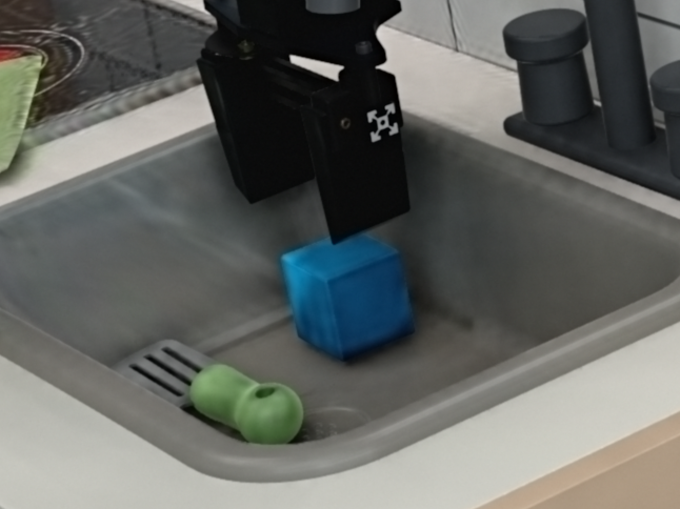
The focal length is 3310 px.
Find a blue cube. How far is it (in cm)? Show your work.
Position in the image: (334, 301)
Edge pixels: (291, 309), (406, 285)
Size in the image = sqrt((406 - 291)**2 + (309 - 285)**2) = 117 px
Actual size ~ 4.1 cm
Distance = focal length * actual size / size in the image = 3310 * 4.1 / 117 = 116.0 cm
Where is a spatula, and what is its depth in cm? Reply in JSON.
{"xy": [220, 402], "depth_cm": 104.4}
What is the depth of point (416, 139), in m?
1.09
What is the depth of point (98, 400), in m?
0.94
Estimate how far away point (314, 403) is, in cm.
106.1
